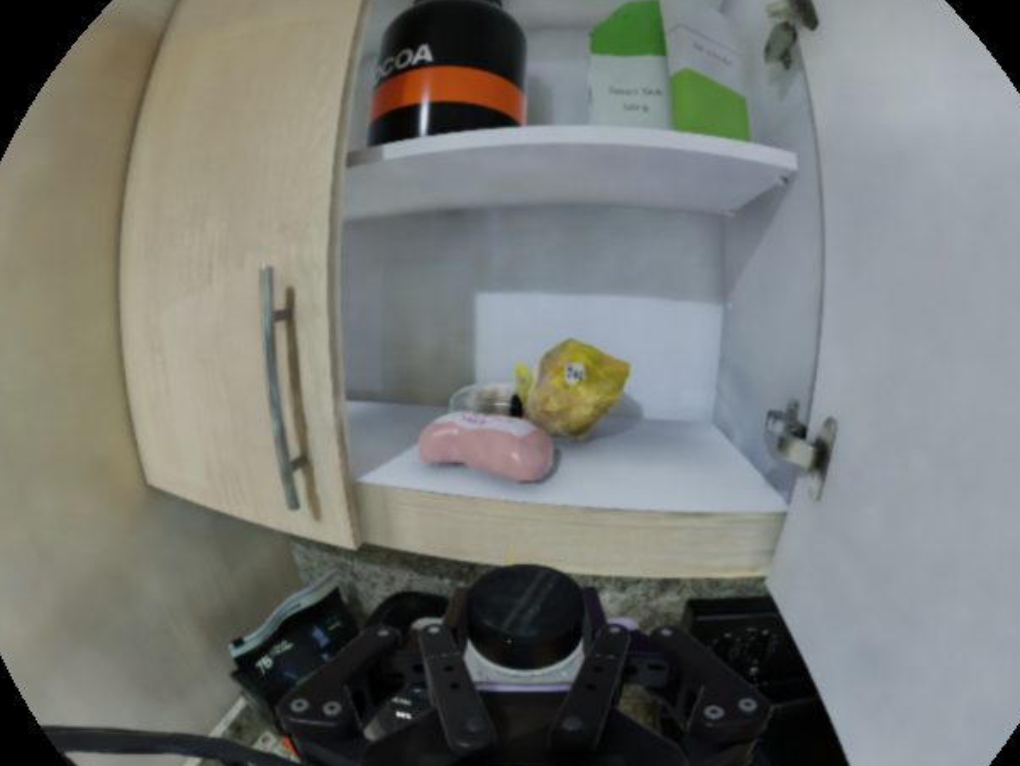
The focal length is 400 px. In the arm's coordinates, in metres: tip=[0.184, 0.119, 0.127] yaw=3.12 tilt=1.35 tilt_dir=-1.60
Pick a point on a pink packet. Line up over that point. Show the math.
Pink packet: at (527, 455)
Where the gripper would land: (522, 723)
Error right in the image ~ 0.001 m
Error up in the image ~ 0.168 m
Image right, in the arm's axes = (cos(yaw), sin(yaw)) = (cos(3.12), sin(3.12)) = (-1.000, 0.022)
Image up, in the arm's axes = (-sin(yaw), cos(yaw)) = (-0.022, -1.000)
Move = error right * image right + error up * image up = 0.001 * (-1.000, 0.022) + 0.168 * (-0.022, -1.000) = (-0.005, -0.168) m
Target = tip + move = (0.184, 0.119) + (-0.005, -0.168) = (0.179, -0.049) m
Distance to move = sqrt((-0.005)**2 + (-0.168)**2) = 0.168 m
Lined up already (within 0.02 m)? 0.168 >= 0.02, so no
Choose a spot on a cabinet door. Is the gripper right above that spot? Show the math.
Cabinet door: at (234, 349)
Where the gripper would land: (522, 723)
Error right in the image ~ -0.280 m
Error up in the image ~ 0.165 m
Image right, in the arm's axes = (cos(yaw), sin(yaw)) = (cos(3.12), sin(3.12)) = (-1.000, 0.022)
Image up, in the arm's axes = (-sin(yaw), cos(yaw)) = (-0.022, -1.000)
Move = error right * image right + error up * image up = -0.280 * (-1.000, 0.022) + 0.165 * (-0.022, -1.000) = (0.276, -0.171) m
Target = tip + move = (0.184, 0.119) + (0.276, -0.171) = (0.460, -0.052) m
Distance to move = sqrt(0.276**2 + (-0.171)**2) = 0.325 m
Lined up (within 0.02 m)? 0.325 >= 0.02, so no
